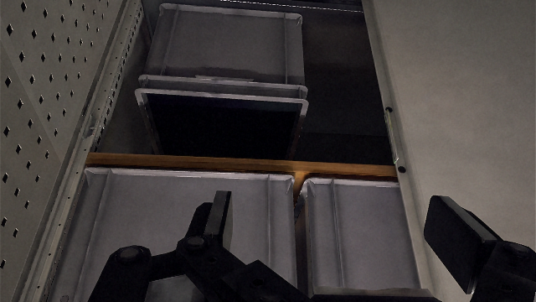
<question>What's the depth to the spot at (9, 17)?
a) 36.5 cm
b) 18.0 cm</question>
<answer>a) 36.5 cm</answer>
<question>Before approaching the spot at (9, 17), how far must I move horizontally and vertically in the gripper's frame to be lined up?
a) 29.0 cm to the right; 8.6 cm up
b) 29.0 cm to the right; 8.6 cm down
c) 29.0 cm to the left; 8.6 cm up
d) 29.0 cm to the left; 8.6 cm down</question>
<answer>c) 29.0 cm to the left; 8.6 cm up</answer>
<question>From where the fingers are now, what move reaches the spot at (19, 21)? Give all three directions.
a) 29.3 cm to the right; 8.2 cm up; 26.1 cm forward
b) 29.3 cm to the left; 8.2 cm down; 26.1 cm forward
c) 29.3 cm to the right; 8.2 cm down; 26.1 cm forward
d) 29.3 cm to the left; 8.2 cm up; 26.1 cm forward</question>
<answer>d) 29.3 cm to the left; 8.2 cm up; 26.1 cm forward</answer>
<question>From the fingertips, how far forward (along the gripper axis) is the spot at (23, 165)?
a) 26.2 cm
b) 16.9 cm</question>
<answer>a) 26.2 cm</answer>
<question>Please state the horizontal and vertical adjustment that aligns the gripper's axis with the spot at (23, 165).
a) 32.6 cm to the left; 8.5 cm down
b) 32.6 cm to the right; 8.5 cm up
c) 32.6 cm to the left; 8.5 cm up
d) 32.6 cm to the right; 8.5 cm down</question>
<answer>a) 32.6 cm to the left; 8.5 cm down</answer>
